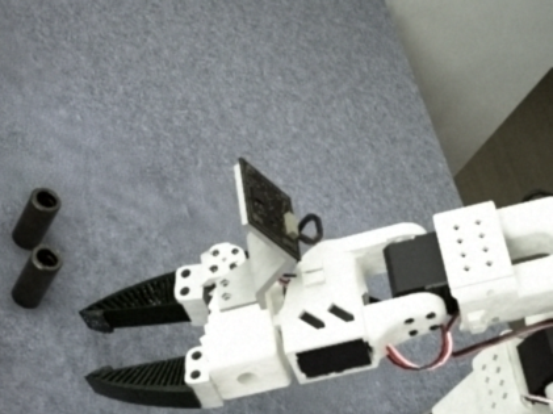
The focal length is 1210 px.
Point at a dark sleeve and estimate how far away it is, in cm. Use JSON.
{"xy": [42, 268], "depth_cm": 64.0}
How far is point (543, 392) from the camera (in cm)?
62.8
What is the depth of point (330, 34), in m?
0.952
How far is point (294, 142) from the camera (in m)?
0.852
